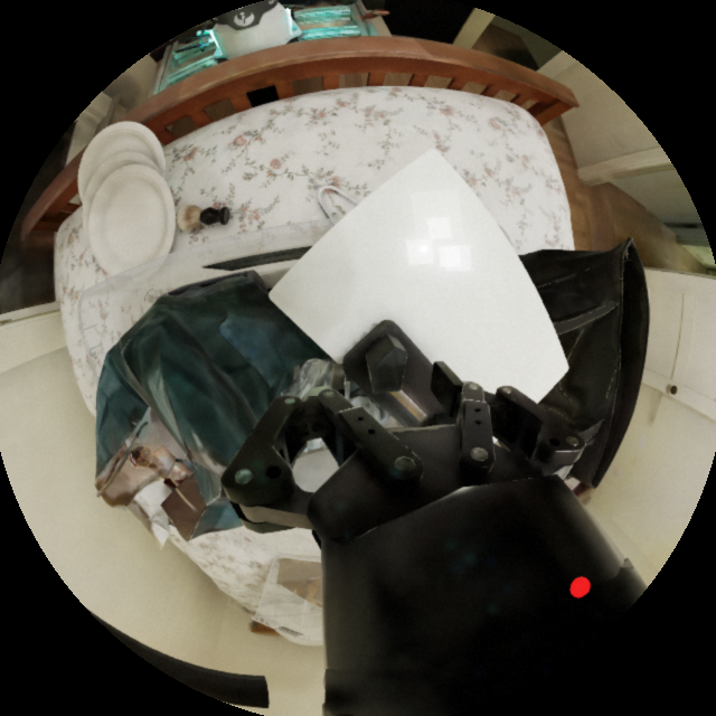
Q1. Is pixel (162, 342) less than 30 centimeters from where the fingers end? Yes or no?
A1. yes

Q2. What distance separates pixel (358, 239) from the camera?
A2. about 19.2 centimeters

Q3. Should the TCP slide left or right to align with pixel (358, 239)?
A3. left

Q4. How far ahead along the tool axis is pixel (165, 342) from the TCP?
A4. about 2.3 centimeters

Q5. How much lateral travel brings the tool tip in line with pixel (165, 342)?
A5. left: 18.4 centimeters

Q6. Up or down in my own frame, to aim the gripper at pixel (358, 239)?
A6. up

